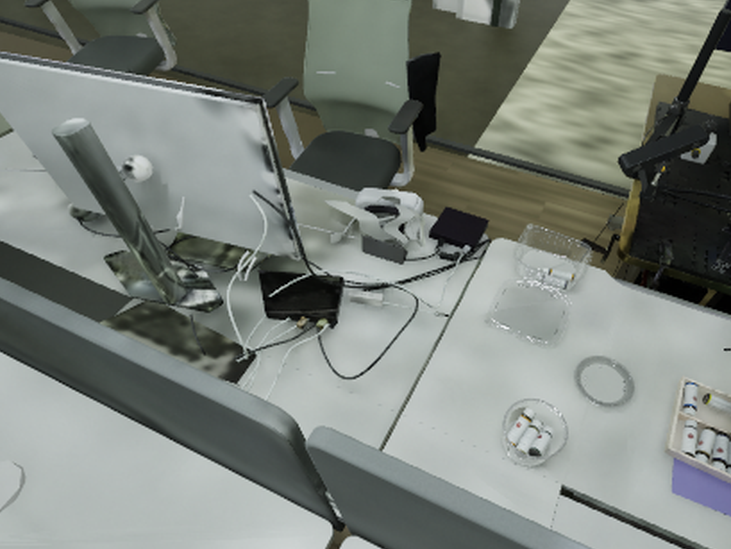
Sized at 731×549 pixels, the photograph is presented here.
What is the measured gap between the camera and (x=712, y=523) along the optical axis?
0.649 metres

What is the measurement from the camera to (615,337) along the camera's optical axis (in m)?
0.930

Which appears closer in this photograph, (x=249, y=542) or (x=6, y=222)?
(x=249, y=542)

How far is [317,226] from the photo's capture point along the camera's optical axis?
1.266m

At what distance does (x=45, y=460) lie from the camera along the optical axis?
0.868 m

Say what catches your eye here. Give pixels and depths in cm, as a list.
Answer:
- clear plastic lid (594, 381): 85.6 cm
- purple sheet (710, 490): 68.3 cm
- monitor (122, 124): 93.4 cm

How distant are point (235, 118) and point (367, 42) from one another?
1276 millimetres

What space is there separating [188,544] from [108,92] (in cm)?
79.9

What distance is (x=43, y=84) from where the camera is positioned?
0.933 meters

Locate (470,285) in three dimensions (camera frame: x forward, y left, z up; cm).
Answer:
(107.4, -27.5, -3.3)

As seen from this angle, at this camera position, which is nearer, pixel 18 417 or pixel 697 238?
pixel 18 417

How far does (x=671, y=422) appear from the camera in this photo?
764 millimetres

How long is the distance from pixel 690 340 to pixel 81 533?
4.181ft

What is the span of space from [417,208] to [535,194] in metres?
1.554

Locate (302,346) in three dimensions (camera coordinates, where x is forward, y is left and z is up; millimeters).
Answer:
(993, 129, -167)

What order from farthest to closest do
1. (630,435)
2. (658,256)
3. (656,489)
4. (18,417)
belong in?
(658,256), (18,417), (630,435), (656,489)

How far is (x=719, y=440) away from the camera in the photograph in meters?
0.721

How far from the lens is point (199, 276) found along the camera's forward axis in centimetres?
115.5
